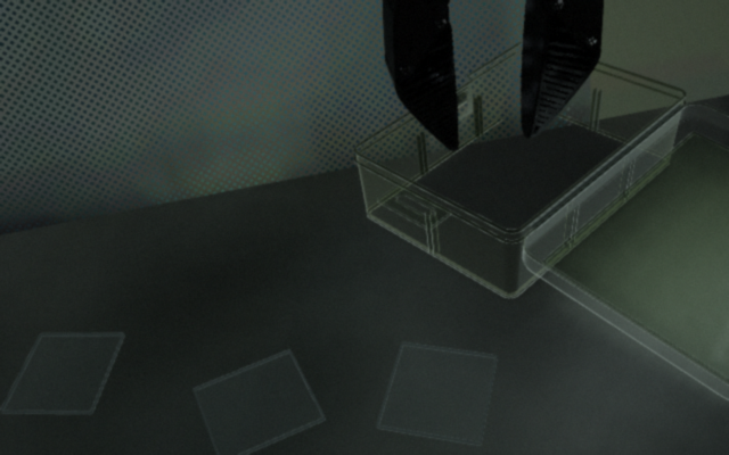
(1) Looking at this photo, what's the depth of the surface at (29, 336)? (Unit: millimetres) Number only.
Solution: 429
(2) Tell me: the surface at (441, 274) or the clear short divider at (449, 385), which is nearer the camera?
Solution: clear short divider at (449, 385)
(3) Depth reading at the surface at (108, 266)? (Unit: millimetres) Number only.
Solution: 465
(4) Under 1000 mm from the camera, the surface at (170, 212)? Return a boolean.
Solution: true
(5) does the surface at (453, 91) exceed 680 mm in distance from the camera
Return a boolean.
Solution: false
